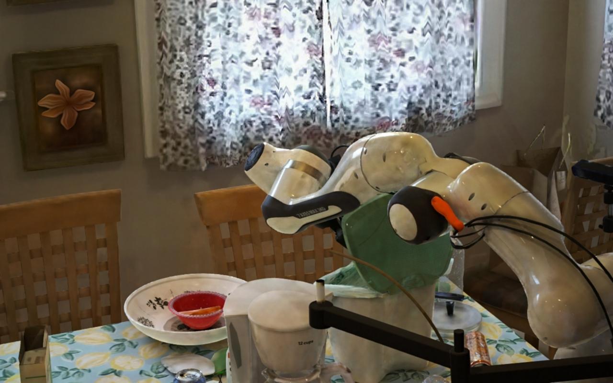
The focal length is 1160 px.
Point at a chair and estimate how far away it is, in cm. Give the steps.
Position in the image: (63, 214)
Edges: (60, 195), (60, 323)
Apparent span = 323 - 195 = 128 px
True span: about 34.9 cm
Depth = focal length * true span / apparent span = 1160 * 34.9 / 128 = 316.3 cm
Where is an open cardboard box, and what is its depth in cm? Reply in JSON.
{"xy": [37, 339], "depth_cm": 243.3}
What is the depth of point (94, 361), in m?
2.636
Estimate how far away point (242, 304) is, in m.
2.196
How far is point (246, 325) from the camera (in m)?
2.165
